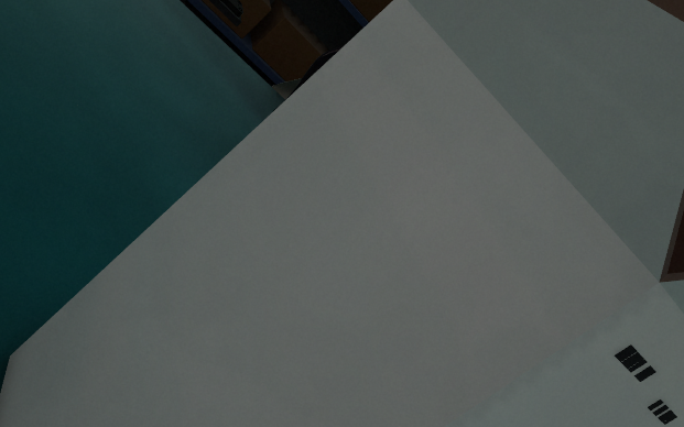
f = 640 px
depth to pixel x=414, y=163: 16.5 centimetres.
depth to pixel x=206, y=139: 64.4 centimetres.
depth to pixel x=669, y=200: 11.1 centimetres.
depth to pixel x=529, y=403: 11.7 centimetres.
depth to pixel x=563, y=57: 14.8 centimetres.
